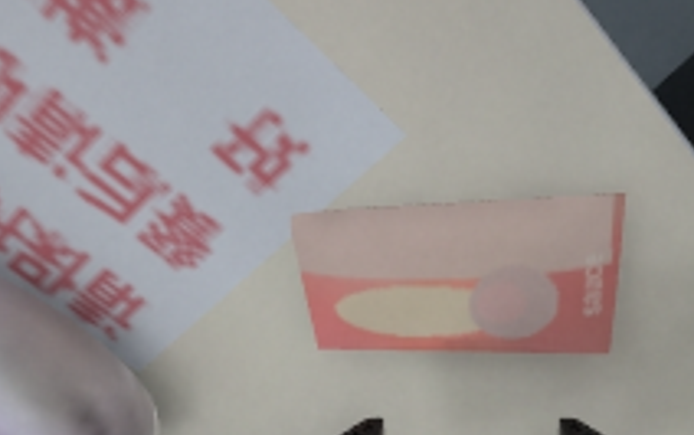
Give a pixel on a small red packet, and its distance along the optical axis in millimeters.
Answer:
(551, 292), 154 millimeters

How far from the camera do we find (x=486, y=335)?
16.3 centimetres

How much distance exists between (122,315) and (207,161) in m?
0.05

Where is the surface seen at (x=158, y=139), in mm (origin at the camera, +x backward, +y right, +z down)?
(-162, -40, -17)

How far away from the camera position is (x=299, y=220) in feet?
0.54

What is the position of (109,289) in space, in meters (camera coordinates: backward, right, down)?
(-0.183, -0.058, 0.019)

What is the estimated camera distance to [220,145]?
6.28 inches

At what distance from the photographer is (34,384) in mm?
173

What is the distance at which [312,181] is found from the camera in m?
0.16

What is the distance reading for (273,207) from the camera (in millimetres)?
164

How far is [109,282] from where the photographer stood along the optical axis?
0.596 feet

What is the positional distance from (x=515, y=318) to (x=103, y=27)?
0.11m

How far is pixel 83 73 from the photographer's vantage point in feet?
0.52
